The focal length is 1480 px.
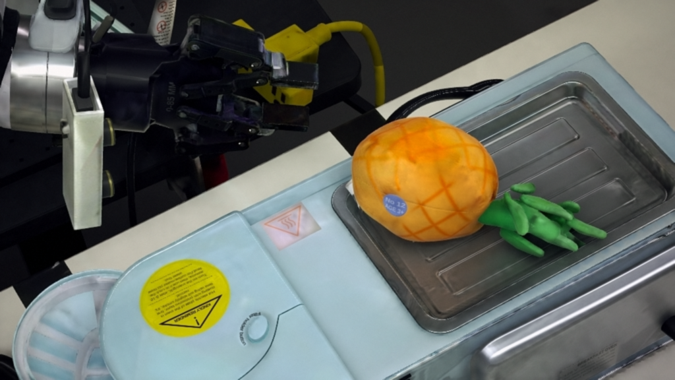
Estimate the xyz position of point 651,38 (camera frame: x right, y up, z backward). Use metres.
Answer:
(0.303, 0.146, -1.428)

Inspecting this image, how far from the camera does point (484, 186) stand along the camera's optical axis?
1015 mm

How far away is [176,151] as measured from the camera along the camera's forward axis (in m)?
1.176

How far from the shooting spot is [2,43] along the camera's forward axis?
107.1 centimetres

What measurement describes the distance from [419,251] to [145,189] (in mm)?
1326

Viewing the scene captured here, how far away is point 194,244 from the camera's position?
106.1 centimetres

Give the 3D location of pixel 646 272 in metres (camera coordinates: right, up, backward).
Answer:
(0.221, -0.059, -1.062)

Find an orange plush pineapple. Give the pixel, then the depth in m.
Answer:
(419, 182), 1.005 m

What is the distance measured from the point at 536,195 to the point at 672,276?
114mm

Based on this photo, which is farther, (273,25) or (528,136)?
(273,25)

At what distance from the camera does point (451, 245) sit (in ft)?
3.473

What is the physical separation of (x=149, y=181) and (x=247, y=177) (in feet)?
0.295

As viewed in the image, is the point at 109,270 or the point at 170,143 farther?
the point at 170,143

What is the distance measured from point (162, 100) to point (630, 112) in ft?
1.161

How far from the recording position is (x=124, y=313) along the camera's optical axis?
102.9 cm

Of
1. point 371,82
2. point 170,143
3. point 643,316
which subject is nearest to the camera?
point 643,316

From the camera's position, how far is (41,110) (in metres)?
1.086

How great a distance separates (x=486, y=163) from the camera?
102.5 cm
